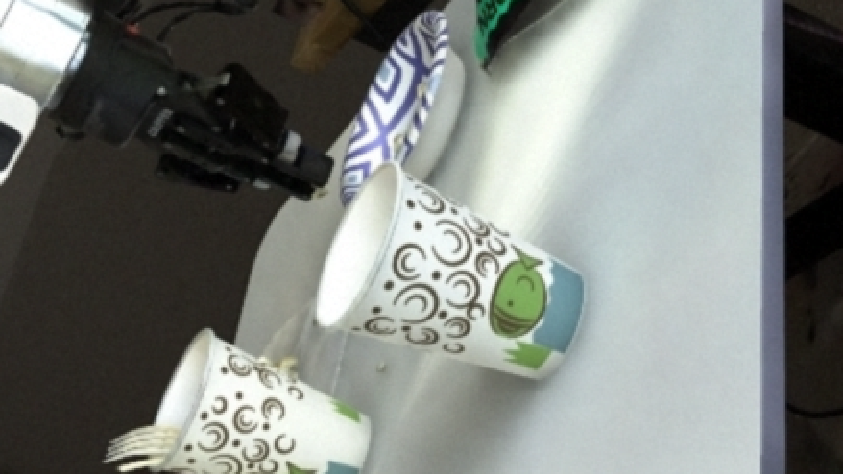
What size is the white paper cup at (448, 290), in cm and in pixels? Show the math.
Physical span ≈ 13.4 cm
Edges: (336, 234), (568, 350)
Span in pixels = sqrt((568 - 336)^2 + (350 - 234)^2) = 259 px
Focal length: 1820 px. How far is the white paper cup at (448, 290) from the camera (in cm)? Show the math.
Depth = focal length * physical span / span in pixels = 1820 * 13.4 / 259 = 94.2 cm
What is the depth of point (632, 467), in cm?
78.9
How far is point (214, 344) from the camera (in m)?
1.075
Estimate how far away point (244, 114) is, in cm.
113.4
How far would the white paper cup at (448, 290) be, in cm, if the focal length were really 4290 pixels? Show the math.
Depth = focal length * physical span / span in pixels = 4290 * 13.4 / 259 = 222.0 cm
